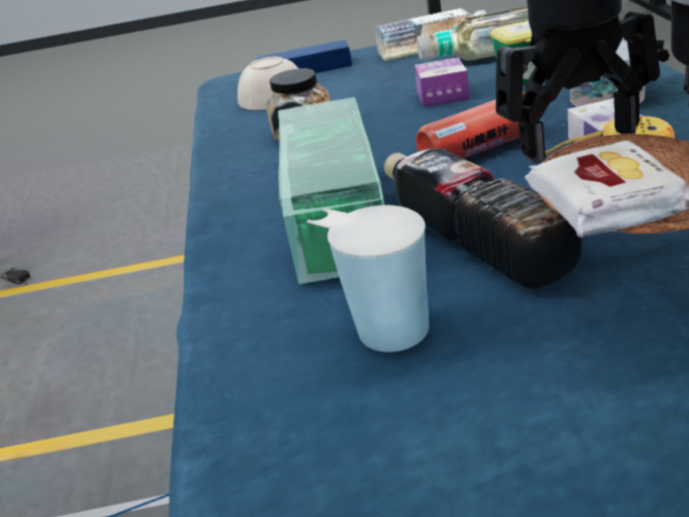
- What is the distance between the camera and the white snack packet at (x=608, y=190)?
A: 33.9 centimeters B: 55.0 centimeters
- B
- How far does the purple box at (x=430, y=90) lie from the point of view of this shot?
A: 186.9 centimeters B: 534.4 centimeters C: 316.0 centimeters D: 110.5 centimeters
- D
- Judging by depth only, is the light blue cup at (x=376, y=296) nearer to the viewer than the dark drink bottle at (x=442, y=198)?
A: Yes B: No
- A
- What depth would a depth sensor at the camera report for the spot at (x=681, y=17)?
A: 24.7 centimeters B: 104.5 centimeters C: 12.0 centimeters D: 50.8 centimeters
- D
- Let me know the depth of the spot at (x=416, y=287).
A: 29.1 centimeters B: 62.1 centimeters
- B
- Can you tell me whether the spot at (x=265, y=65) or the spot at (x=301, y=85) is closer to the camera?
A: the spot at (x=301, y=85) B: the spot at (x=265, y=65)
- A
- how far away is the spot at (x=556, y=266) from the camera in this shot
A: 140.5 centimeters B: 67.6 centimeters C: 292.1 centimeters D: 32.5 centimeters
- B
